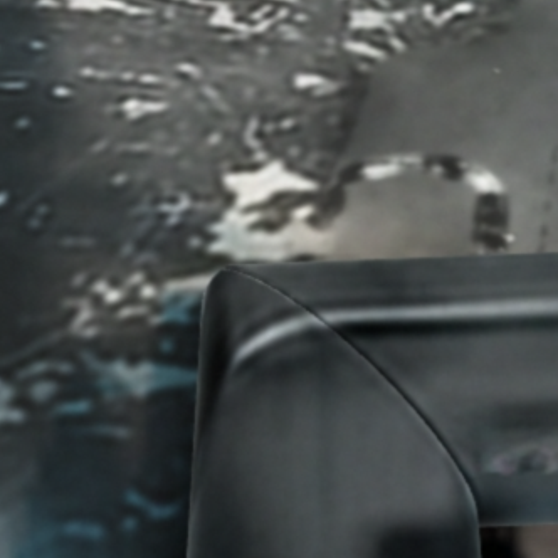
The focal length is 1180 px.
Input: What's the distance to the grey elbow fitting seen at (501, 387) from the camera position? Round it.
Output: Around 11 centimetres.
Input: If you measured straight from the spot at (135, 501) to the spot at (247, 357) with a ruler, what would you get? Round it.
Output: Around 3 centimetres.
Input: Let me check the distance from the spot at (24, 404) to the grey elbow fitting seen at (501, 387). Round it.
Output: Around 6 centimetres.
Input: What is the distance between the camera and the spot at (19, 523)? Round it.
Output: Around 13 centimetres.
